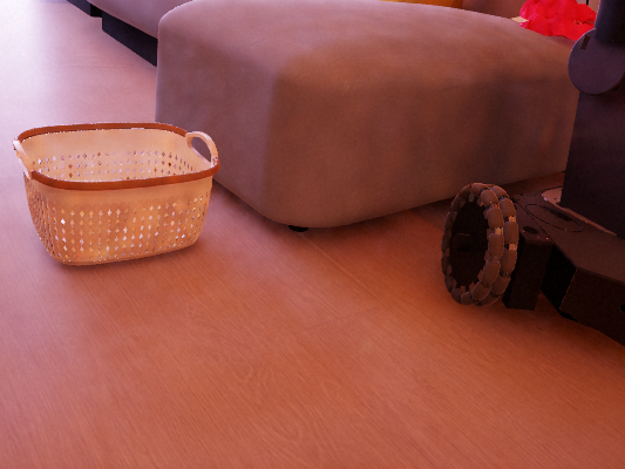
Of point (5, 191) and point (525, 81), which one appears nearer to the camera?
point (5, 191)

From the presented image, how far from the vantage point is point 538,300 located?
42.14 inches

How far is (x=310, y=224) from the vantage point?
3.441ft

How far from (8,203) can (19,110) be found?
19.39 inches

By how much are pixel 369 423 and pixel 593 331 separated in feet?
1.625

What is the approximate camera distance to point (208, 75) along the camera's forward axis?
1.121 meters

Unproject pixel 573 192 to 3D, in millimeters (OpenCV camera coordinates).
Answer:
(464, -74, 1066)

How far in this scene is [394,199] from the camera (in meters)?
1.138

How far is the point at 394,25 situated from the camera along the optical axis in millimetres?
1150

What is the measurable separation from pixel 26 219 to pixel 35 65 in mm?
973

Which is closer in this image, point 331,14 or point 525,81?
point 331,14

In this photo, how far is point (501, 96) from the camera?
1.218m

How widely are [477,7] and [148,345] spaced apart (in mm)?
1591

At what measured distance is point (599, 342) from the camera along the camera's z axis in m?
0.983

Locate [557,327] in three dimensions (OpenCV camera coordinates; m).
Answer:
(0.409, 0.156, 1.002)

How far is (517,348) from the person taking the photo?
928 mm

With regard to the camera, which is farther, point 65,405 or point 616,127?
point 616,127

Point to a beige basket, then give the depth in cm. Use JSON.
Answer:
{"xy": [94, 236], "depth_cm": 88.2}
